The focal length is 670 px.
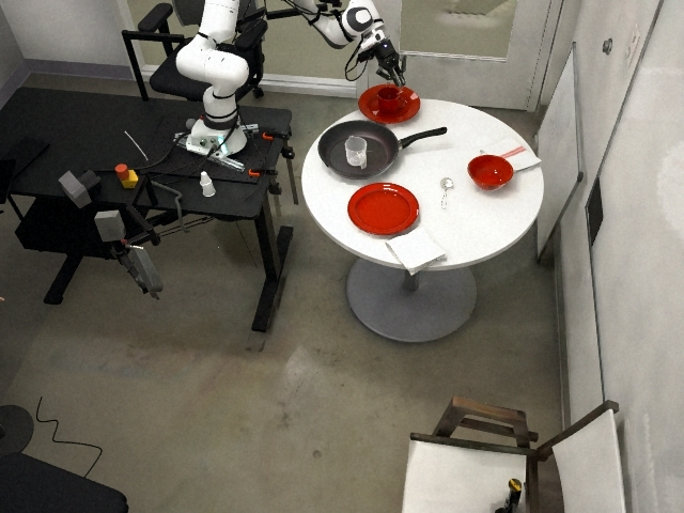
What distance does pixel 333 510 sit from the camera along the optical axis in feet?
8.16

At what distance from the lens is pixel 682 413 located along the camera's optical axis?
1515mm

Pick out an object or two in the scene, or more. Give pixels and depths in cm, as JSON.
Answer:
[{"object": "red plate", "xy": [373, 207], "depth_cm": 244.7}, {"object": "leaning whiteboard", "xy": [556, 148], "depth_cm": 325.4}, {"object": "armchair", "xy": [583, 456], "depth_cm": 197.0}, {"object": "white napkin", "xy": [423, 251], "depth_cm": 228.6}, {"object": "black frying pan", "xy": [377, 136], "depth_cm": 268.2}, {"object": "red mug", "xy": [387, 107], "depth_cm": 275.1}]

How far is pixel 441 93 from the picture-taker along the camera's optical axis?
154.64 inches

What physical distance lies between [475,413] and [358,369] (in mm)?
856

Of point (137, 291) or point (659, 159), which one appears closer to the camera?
point (659, 159)

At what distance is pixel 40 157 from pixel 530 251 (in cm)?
220.7

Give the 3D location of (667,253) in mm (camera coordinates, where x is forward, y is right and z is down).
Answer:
(1719, 833, -7)

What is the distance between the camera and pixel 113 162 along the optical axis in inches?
99.94

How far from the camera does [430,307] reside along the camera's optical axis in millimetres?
3029

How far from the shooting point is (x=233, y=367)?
288.8cm

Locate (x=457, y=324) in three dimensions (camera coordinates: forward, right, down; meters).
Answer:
(2.975, 0.514, 0.301)

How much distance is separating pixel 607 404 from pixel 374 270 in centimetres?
145.1

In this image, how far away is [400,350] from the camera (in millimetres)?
2919

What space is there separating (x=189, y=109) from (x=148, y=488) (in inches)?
58.92

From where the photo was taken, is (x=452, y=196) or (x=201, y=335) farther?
(x=201, y=335)

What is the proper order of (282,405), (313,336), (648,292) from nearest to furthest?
(648,292) < (282,405) < (313,336)

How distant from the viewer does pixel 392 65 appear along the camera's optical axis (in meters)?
2.49
